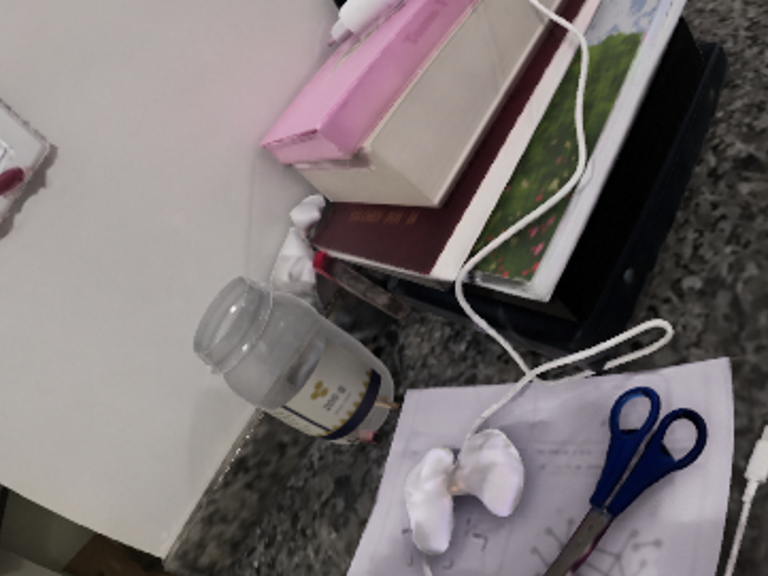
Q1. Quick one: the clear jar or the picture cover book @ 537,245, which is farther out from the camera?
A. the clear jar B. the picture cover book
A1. A

